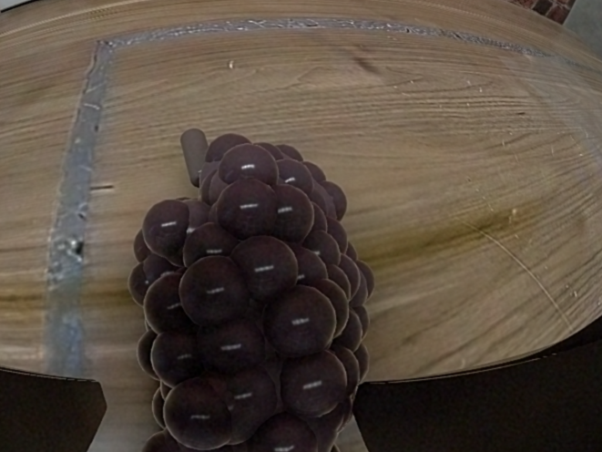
Need to know the nearer one: the surface at (x=44, y=286) or the surface at (x=296, y=147).
=> The surface at (x=44, y=286) is the nearer one.
Not the pixel distance, the real one: how far is the surface at (x=460, y=434) from the surface at (x=44, y=286)?
=> I'd say 15.7 centimeters.
Figure out whether the surface at (x=219, y=133) or the surface at (x=293, y=316) is nearer the camera.
=> The surface at (x=293, y=316) is the nearer one.
Camera-to-surface at (x=460, y=434) range?
=> I'd say 4.4 centimeters.
Estimate the true distance between the surface at (x=296, y=147) and the surface at (x=293, y=316).
=> Approximately 12.0 centimeters.
I need to know if the surface at (x=114, y=162) is closer than 37 centimeters to the camera.
=> yes
I'm checking: the surface at (x=162, y=307) further than 3 centimeters from the camera?
=> yes
Q: distance between the surface at (x=162, y=307) and the surface at (x=114, y=162)?
=> That's roughly 11.2 centimeters.
